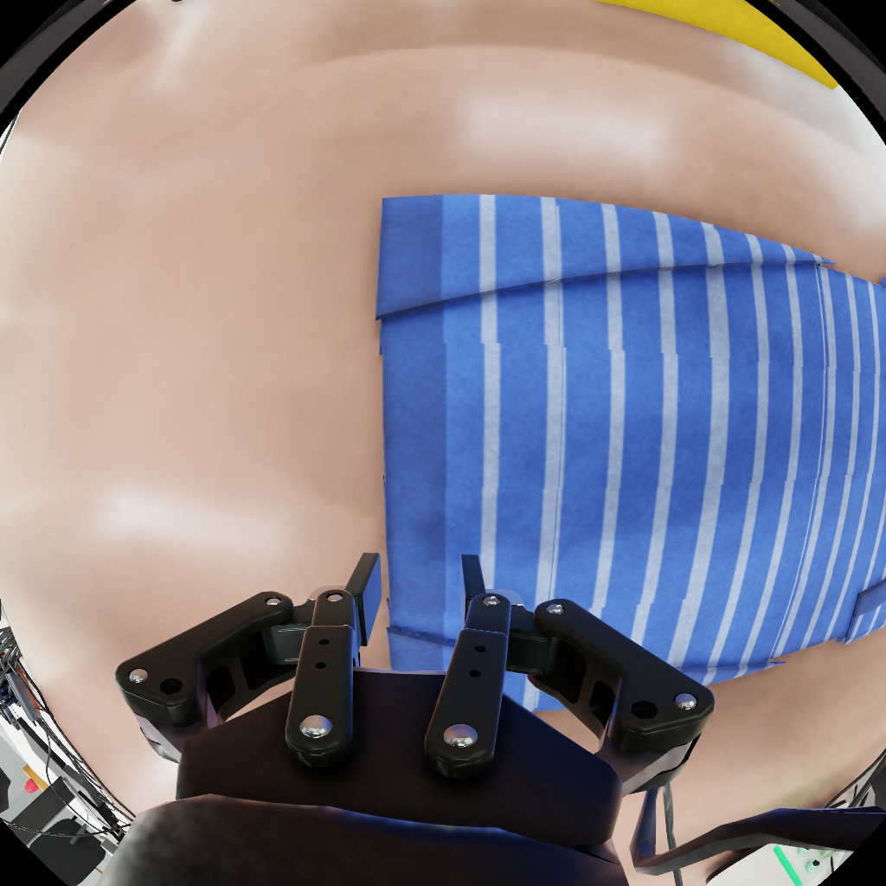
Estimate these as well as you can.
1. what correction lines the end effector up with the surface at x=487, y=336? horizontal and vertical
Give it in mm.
27 mm to the right, then 95 mm up.
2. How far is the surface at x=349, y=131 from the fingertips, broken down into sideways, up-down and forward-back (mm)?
39 mm to the left, then 208 mm up, then 28 mm forward.
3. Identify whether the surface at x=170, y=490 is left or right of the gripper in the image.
Left.
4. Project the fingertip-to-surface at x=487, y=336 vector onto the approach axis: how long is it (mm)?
16 mm.
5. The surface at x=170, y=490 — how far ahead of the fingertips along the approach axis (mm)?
35 mm.
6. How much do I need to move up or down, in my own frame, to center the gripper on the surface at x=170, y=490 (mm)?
21 mm up.
